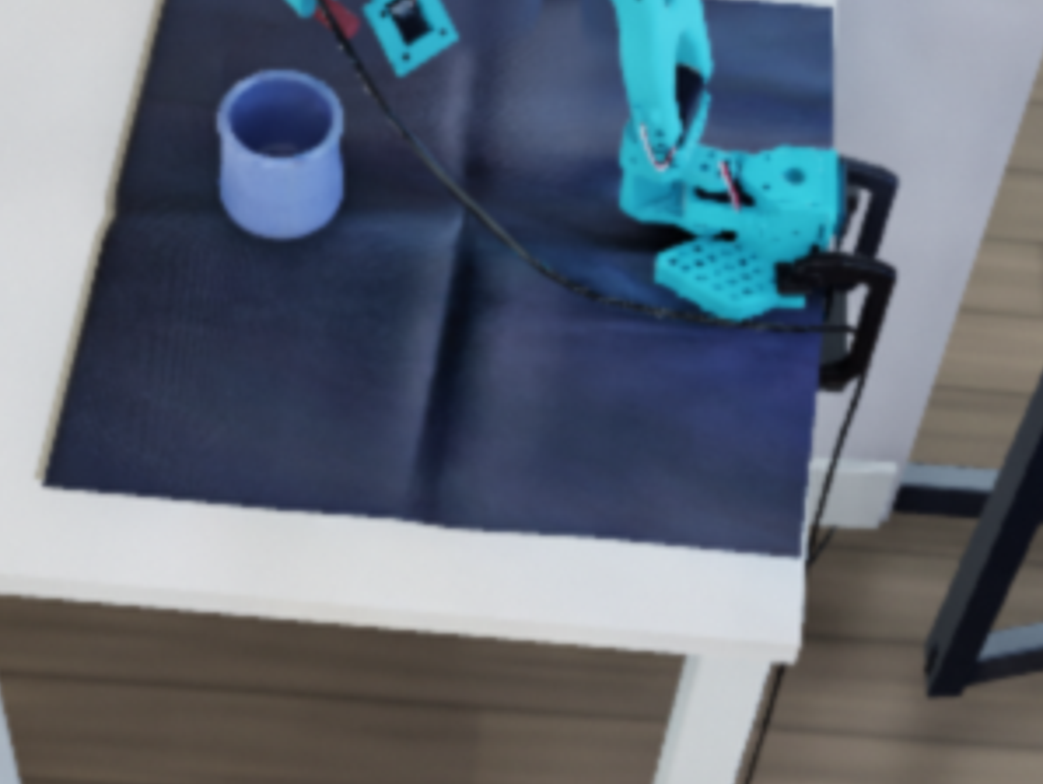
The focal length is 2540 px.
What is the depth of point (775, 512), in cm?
139.1
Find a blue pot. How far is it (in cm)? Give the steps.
Position in the image: (267, 141)
Opposite edges: (280, 70), (280, 238)
Size in the image = 238 − 70 = 168 px
Physical size ≈ 9.4 cm
Depth = focal length × physical size / size in the image = 2540 × 9.4 / 168 = 142.1 cm
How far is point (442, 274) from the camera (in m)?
1.449
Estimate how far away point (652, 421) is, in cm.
141.3
